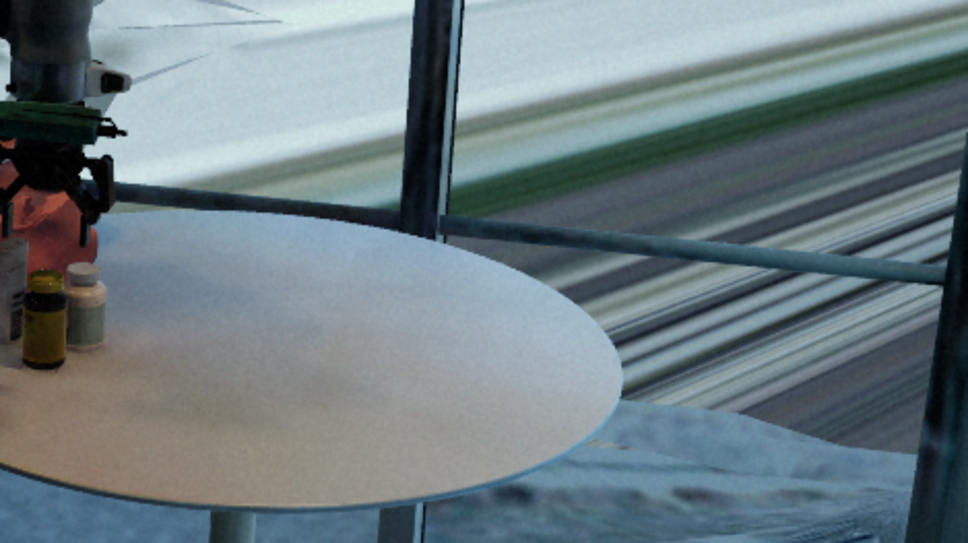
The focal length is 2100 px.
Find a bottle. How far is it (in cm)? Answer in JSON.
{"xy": [46, 323], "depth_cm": 235.0}
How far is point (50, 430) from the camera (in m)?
2.222
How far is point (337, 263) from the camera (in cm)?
277.0
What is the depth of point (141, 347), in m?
2.453
